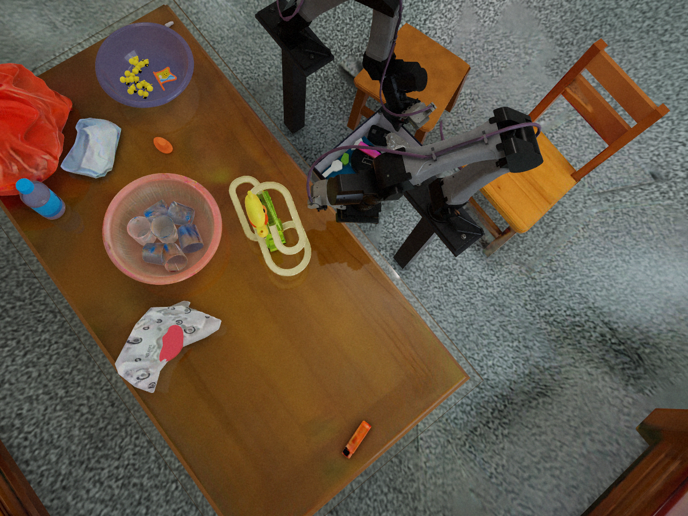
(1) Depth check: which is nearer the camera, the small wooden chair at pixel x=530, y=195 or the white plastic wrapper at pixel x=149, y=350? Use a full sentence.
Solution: The small wooden chair at pixel x=530, y=195 and the white plastic wrapper at pixel x=149, y=350 differ in depth, and the closer of them is the white plastic wrapper.
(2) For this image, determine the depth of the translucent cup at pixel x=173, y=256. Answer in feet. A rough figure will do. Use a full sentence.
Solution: The picture puts the translucent cup at pixel x=173, y=256 at a depth of 4 ft.
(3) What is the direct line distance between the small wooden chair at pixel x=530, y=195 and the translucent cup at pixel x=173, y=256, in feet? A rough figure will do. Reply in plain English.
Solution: Straight-line distance, the small wooden chair at pixel x=530, y=195 to the translucent cup at pixel x=173, y=256: 3 ft.
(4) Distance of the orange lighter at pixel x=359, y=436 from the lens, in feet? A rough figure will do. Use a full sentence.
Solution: The distance from the camera to the orange lighter at pixel x=359, y=436 is 4 ft.
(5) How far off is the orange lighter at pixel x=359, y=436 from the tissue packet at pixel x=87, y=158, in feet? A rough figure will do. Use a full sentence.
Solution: distance from the tissue packet at pixel x=87, y=158 to the orange lighter at pixel x=359, y=436 is roughly 3 ft
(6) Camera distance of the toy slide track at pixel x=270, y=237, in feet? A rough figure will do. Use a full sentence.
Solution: In this image, the depth of the toy slide track at pixel x=270, y=237 is roughly 4 ft.
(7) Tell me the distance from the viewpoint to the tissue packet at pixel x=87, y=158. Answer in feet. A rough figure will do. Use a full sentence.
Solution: The tissue packet at pixel x=87, y=158 appears at a camera distance of 4 ft.
